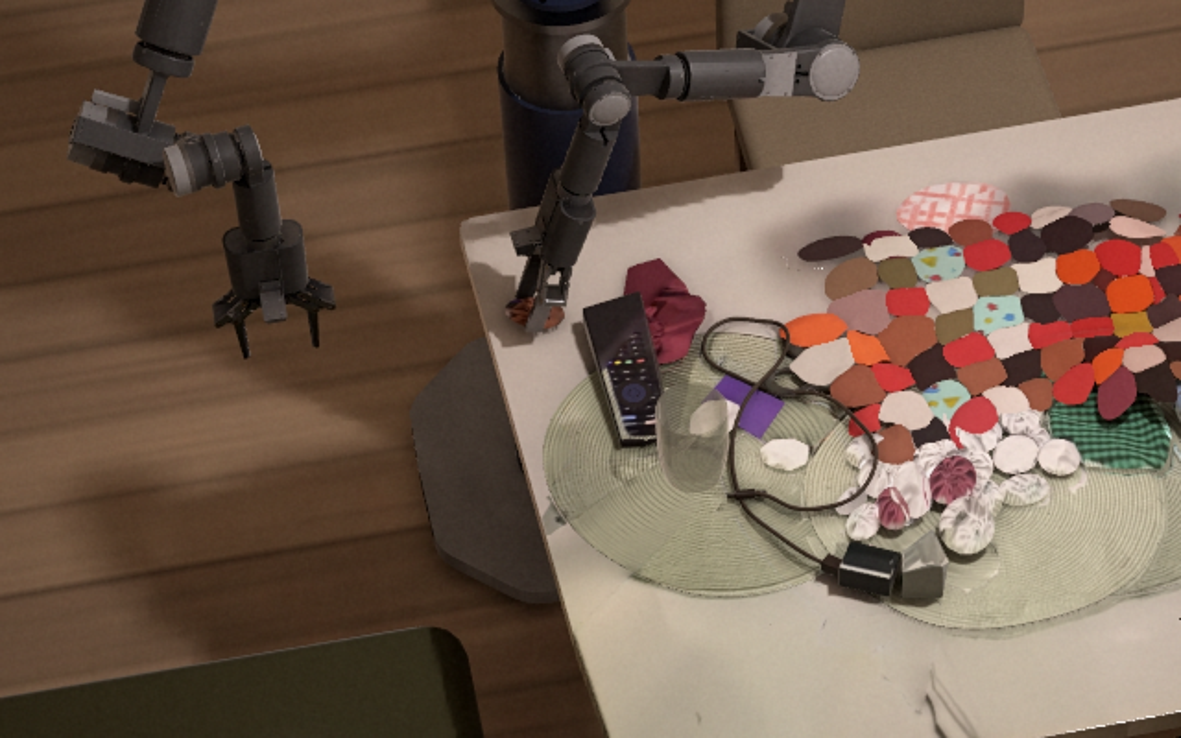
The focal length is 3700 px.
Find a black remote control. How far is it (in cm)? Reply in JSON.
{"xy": [622, 329], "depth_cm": 444.9}
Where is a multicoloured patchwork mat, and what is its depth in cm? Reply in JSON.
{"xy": [903, 408], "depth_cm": 436.0}
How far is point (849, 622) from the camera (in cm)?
417.4
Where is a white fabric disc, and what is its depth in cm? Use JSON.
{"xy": [1026, 456], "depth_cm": 430.6}
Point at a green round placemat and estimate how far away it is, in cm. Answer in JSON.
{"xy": [582, 438], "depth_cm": 437.4}
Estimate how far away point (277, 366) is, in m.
5.476
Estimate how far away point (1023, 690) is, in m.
4.100
